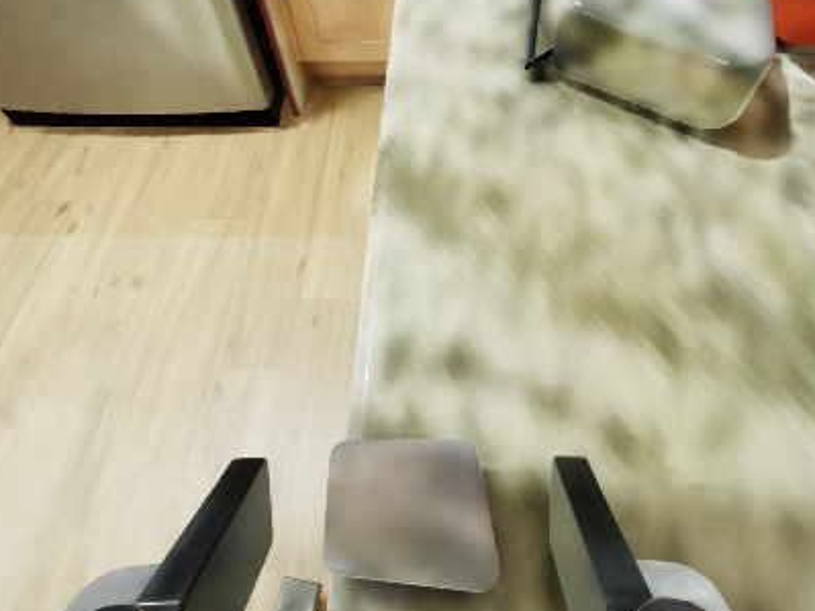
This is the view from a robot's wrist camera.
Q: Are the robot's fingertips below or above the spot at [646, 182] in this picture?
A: below
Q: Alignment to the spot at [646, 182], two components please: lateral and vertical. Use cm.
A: right: 8.0, up: 6.3
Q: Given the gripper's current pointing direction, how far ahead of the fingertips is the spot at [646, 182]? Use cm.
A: 8.0
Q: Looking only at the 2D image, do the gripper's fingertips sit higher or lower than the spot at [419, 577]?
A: higher
